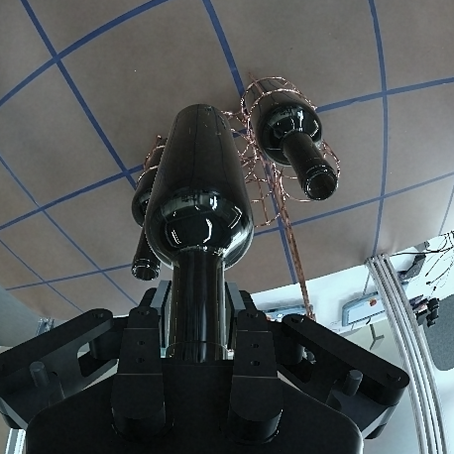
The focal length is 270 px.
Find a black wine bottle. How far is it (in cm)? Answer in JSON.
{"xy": [181, 229], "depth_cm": 14.6}
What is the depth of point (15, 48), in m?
0.321
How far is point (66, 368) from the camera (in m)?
0.077
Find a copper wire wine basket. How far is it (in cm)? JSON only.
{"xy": [254, 146], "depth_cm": 31.4}
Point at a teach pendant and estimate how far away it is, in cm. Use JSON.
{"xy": [366, 310], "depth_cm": 94.0}
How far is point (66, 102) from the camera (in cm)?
39.3
